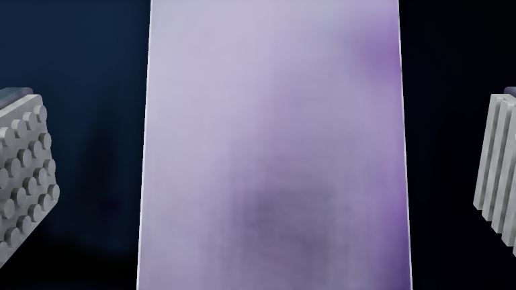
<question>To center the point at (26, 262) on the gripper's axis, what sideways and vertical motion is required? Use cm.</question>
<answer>left: 6.0 cm, down: 3.8 cm</answer>
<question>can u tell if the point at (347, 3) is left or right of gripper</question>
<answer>right</answer>
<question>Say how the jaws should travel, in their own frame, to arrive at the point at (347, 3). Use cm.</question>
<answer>right: 2.0 cm, up: 2.3 cm, forward: 3.0 cm</answer>
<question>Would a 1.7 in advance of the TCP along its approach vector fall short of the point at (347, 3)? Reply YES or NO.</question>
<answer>NO</answer>
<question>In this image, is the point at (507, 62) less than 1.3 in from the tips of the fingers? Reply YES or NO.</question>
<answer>NO</answer>
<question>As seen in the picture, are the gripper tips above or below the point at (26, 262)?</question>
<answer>above</answer>
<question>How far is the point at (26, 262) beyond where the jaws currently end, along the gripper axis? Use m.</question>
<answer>about 0.007 m</answer>
